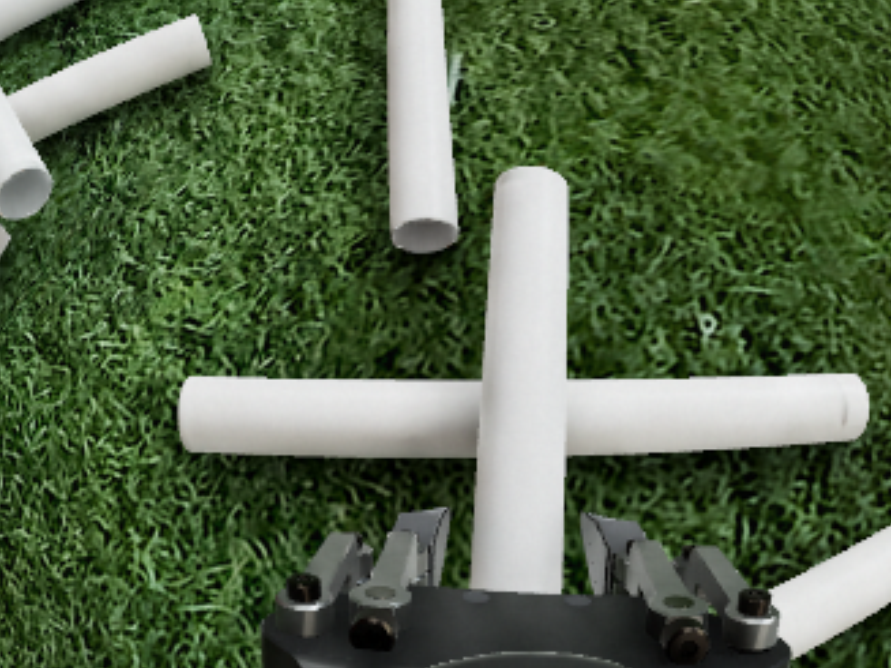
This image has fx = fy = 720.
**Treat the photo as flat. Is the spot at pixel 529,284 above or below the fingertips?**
Above

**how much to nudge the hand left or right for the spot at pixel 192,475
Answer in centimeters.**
Left 13.0 cm

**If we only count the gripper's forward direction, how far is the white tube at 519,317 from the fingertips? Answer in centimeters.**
2.2 cm

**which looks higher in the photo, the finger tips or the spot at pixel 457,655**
The finger tips

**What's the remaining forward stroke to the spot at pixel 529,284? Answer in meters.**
0.028 m

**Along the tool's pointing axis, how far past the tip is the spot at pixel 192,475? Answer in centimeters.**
4.2 cm

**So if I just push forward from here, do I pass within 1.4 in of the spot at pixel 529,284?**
No

